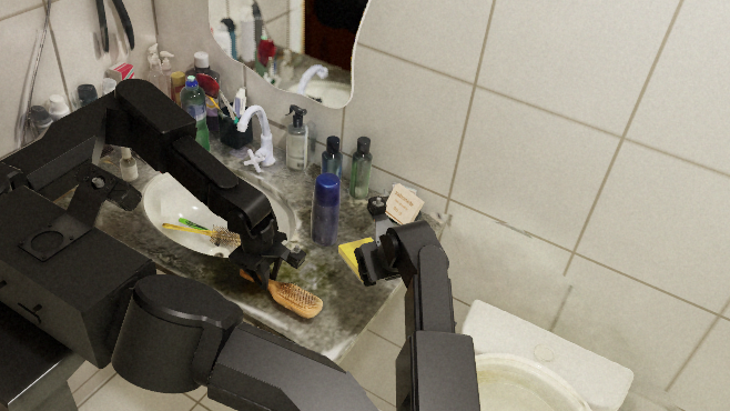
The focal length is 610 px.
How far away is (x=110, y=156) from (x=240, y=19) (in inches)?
18.22

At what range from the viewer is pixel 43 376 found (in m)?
0.798

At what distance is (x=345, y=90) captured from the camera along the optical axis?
4.492 ft

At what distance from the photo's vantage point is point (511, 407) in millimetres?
1329

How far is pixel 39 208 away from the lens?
861mm

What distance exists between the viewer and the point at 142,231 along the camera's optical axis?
1.319 meters

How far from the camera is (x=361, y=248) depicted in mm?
1021

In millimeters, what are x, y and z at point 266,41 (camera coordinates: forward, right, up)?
(1413, -226, 377)

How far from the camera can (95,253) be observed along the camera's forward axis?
807mm

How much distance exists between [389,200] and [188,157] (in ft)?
1.553

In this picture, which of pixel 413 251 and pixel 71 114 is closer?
pixel 413 251

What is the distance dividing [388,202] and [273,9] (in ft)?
1.635

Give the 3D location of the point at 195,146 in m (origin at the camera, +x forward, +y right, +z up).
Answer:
(1.131, -0.311, 0.109)

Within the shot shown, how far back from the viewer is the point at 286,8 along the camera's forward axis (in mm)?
1332

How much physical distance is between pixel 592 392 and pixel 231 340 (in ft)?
2.724

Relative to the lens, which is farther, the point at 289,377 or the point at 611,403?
the point at 611,403

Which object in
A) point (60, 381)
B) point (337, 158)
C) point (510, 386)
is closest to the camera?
point (60, 381)
